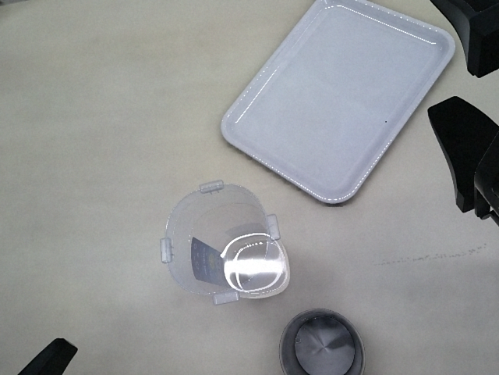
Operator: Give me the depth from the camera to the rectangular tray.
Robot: ~46.9 centimetres
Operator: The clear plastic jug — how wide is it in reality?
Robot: ~8.9 centimetres
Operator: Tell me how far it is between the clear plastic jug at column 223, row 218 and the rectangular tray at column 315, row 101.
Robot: ~21.5 centimetres
